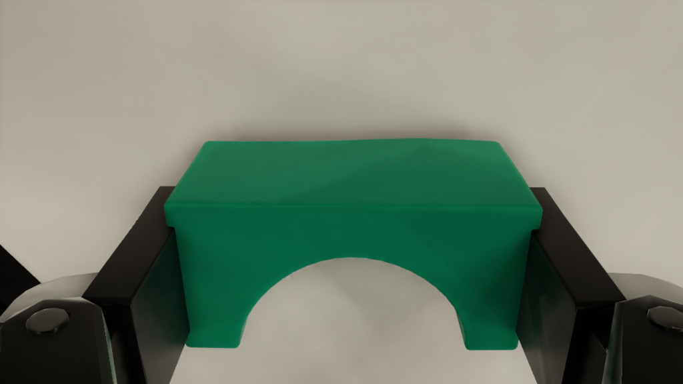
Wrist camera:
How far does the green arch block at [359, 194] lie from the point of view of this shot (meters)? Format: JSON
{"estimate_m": 0.10}

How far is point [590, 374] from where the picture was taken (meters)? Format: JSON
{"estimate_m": 0.08}

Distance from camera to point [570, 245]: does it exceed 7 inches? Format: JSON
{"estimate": false}

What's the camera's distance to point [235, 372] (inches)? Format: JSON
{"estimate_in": 6}

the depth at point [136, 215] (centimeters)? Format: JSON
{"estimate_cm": 13}

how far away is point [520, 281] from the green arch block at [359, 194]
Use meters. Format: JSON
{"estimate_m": 0.03}

